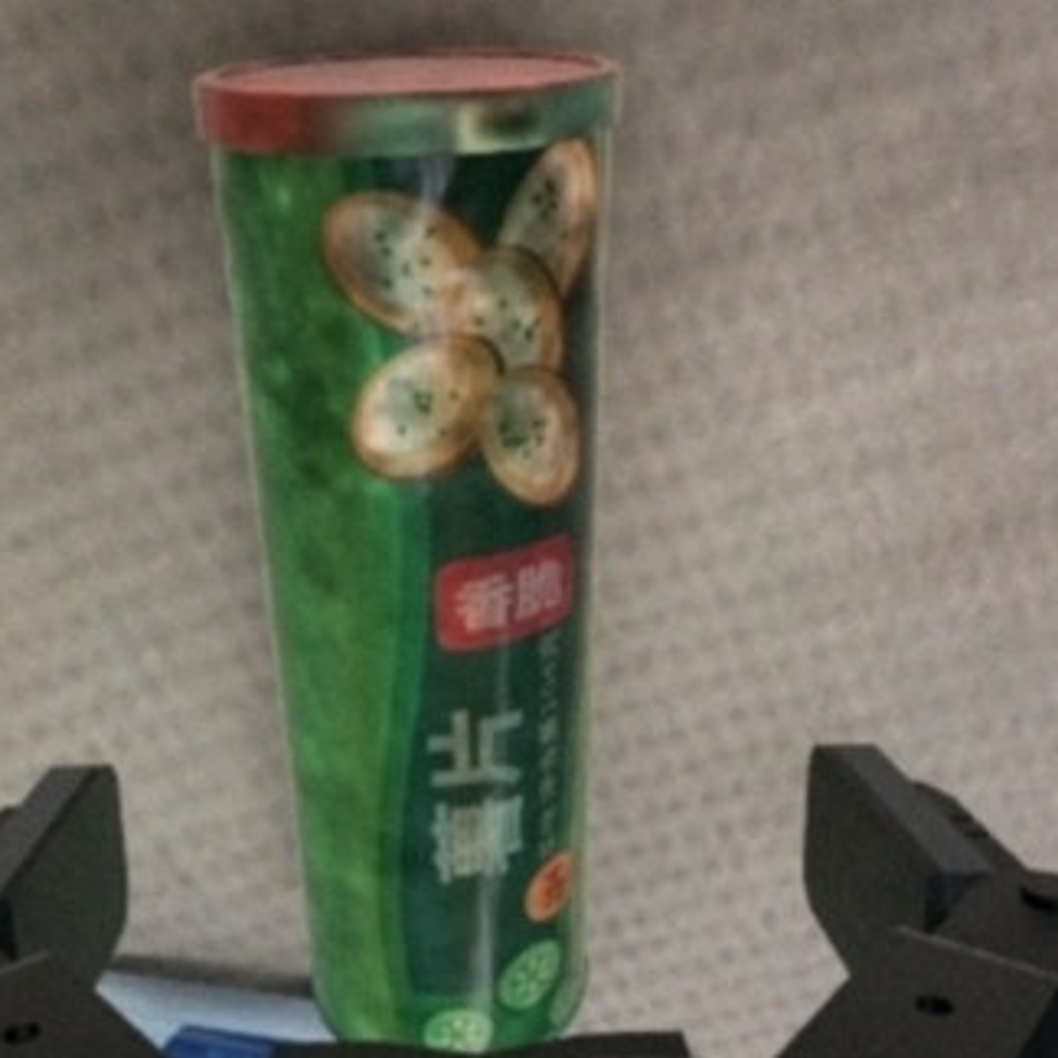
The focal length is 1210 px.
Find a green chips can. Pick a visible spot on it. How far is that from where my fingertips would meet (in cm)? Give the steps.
Where the fingertips would meet: pixel (464, 807), depth ≈ 15.7 cm
Green chips can: pixel (380, 279), depth ≈ 18.6 cm
Ahead = object depth − fingertip depth = 18.6 − 15.7 = 2.9 cm
Right of the fingertips ≈ -1.3 cm
Down from the fingertips ≈ -7.6 cm
Straight-line distance = √(ahead² + right² + down²) = √(2.9² + (-1.3)² + (-7.6)²) = 8.2 cm
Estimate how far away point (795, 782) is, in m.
0.320
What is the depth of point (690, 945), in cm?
34.7
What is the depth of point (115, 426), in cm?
26.7
